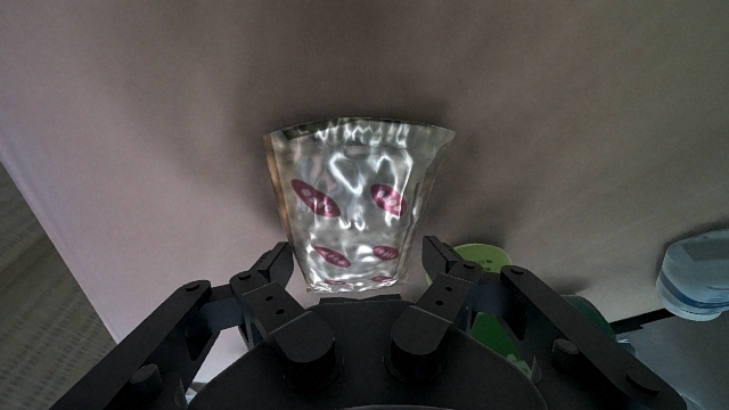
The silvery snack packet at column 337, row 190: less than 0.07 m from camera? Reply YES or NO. NO
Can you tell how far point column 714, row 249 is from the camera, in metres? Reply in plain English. Its depth is about 0.177 m.
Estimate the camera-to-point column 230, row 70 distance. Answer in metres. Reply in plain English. 0.081 m or so.
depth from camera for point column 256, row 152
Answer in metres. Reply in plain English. 0.105 m, roughly.
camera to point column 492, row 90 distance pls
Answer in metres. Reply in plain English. The camera is 0.092 m from point column 492, row 90.
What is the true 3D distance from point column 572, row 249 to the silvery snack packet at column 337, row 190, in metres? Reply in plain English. roughly 0.222 m
